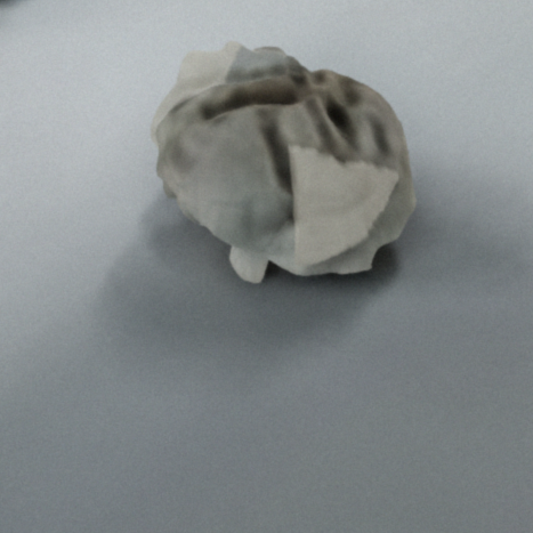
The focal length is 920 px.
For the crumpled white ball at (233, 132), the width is 40 mm.
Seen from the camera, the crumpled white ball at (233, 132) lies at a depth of 139 mm.
